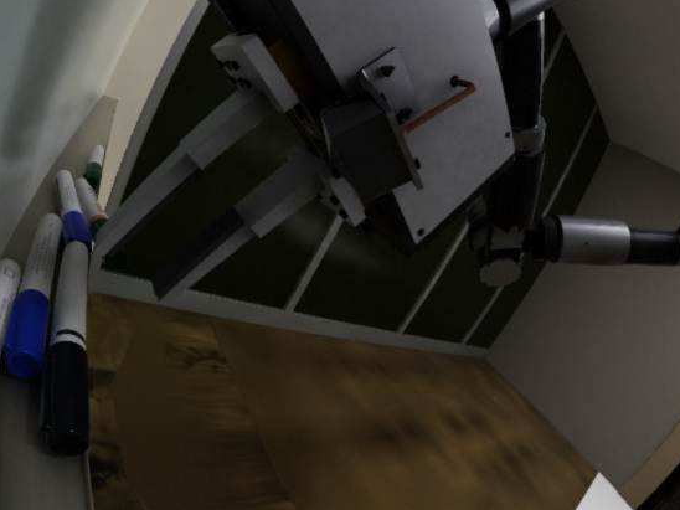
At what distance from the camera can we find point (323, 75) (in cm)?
10.9

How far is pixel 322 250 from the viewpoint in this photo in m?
1.933

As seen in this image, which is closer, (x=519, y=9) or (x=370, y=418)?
(x=519, y=9)

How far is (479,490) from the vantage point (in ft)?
5.064

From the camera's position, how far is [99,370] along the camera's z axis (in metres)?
1.047

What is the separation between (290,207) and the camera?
0.140 meters

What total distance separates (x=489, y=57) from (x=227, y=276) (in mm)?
1730

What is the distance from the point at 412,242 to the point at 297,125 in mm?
72

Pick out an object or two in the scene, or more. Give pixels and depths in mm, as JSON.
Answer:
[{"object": "marker", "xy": [75, 300], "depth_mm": 142}]

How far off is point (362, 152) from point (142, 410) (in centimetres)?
123.1

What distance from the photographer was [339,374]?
1935mm

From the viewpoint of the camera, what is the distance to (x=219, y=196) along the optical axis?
5.061 ft

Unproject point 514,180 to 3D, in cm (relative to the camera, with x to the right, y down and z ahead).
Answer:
(15.9, -6.8, 31.5)

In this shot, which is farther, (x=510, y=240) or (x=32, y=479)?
(x=510, y=240)

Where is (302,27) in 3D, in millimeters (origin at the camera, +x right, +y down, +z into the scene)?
(-9, -67, 98)

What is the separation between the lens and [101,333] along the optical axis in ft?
3.952

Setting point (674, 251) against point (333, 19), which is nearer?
point (333, 19)

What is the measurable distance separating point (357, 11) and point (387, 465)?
5.394 feet
